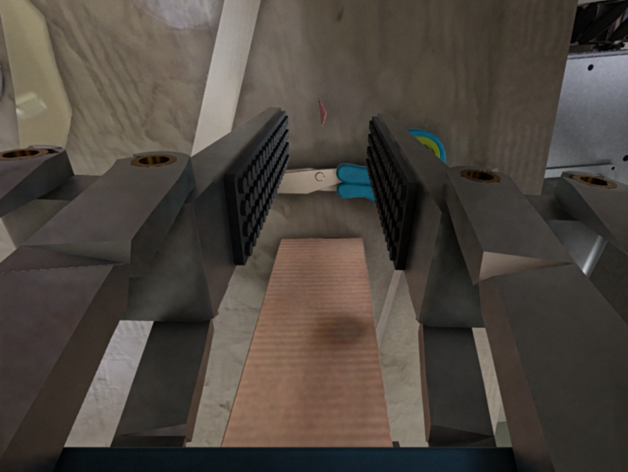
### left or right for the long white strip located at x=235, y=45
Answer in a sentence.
Compared with the jaws, the long white strip located at x=235, y=45 is off to the left.

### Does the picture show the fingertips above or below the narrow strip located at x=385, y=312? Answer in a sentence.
In the picture, the fingertips are above the narrow strip located at x=385, y=312.

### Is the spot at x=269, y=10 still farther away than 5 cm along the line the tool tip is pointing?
Yes

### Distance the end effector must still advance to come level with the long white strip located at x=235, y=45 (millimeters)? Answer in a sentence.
The approach depth from the fingertips to the long white strip located at x=235, y=45 is about 60 mm.

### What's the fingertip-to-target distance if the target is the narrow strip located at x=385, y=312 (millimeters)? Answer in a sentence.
The Euclidean distance from the gripper fingertips to the narrow strip located at x=385, y=312 is 161 mm.

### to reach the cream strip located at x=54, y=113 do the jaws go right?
No

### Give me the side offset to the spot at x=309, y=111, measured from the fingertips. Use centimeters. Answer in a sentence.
Measured left/right from the fingertips, the spot at x=309, y=111 sits 1.1 cm to the left.

